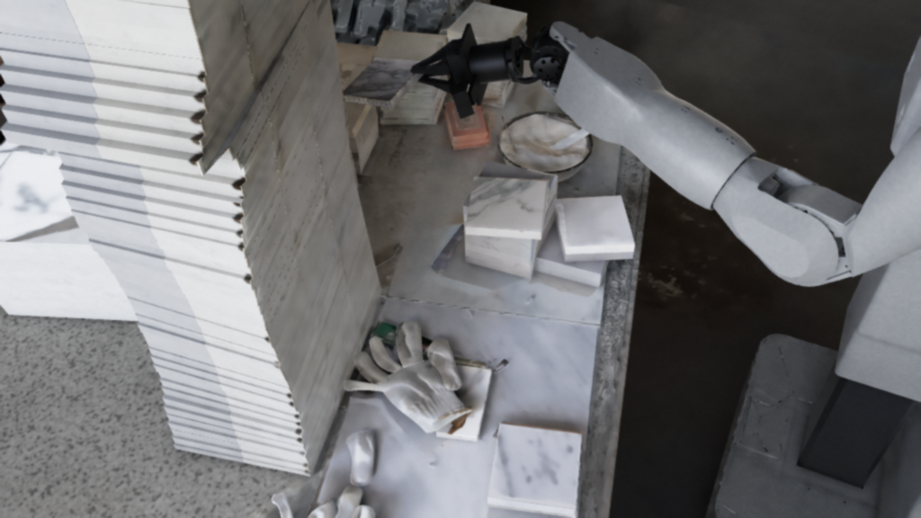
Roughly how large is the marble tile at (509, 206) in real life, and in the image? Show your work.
Actual size ≈ 10.2 cm
Endpoints: (469, 204), (545, 209)
Size in pixels = √((545 - 469)² + (209 - 204)²) = 76 px
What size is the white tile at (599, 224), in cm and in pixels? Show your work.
Actual size ≈ 10.0 cm
Endpoints: (559, 226), (629, 223)
Size in pixels = √((629 - 559)² + (226 - 223)²) = 70 px
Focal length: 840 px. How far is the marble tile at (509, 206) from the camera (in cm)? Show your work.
Depth = focal length × actual size / size in pixels = 840 × 10.2 / 76 = 112.7 cm
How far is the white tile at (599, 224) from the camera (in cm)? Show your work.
Depth = focal length × actual size / size in pixels = 840 × 10.0 / 70 = 120.0 cm
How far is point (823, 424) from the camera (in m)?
1.514
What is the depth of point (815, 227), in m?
1.011
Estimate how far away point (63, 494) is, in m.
1.016
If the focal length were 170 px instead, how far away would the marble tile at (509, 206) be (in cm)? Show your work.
Depth = focal length × actual size / size in pixels = 170 × 10.2 / 76 = 22.8 cm
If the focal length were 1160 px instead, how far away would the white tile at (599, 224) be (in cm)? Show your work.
Depth = focal length × actual size / size in pixels = 1160 × 10.0 / 70 = 165.7 cm
